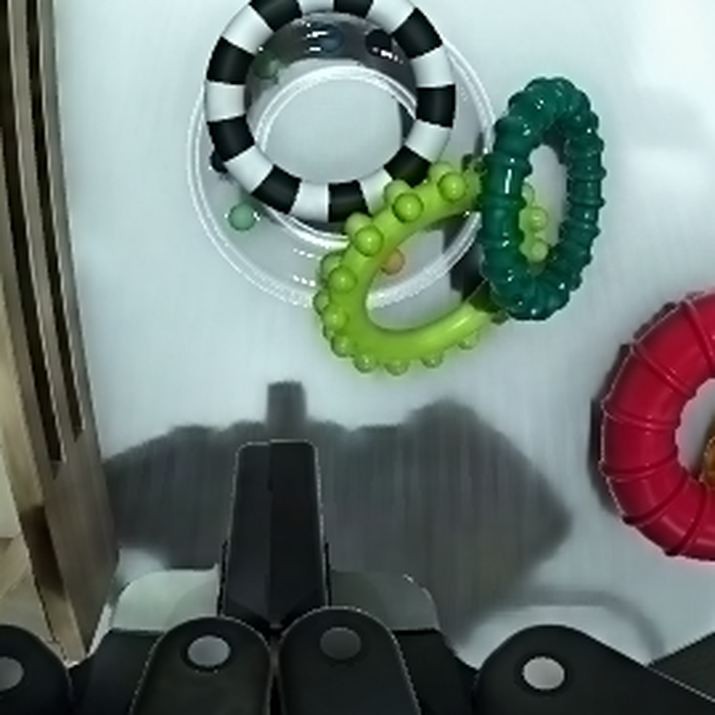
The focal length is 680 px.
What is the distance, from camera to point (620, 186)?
197mm

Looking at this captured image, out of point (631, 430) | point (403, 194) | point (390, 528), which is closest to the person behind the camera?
point (403, 194)

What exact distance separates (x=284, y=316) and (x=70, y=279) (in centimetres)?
6.5

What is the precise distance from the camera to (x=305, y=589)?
0.072 m

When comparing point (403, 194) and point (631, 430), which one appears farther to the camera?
point (631, 430)

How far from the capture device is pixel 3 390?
147mm

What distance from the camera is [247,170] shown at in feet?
0.503

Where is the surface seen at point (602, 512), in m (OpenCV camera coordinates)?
(0.093, 0.060, 0.245)

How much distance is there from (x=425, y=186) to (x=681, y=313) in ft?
0.328

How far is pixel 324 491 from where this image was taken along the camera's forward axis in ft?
0.746

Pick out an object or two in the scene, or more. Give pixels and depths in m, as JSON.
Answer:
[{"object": "light green ring", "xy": [364, 231], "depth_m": 0.152}, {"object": "dark green ring", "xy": [528, 128], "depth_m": 0.144}, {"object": "striped ring", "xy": [221, 83], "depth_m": 0.143}]

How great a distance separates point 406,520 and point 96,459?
0.107 m

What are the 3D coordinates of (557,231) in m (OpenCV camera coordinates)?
(0.062, -0.037, 0.200)

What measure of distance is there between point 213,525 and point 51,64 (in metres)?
0.159

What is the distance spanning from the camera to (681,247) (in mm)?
207

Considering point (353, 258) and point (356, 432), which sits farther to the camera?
point (356, 432)

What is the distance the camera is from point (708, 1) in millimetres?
176

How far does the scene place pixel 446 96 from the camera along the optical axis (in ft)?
0.495
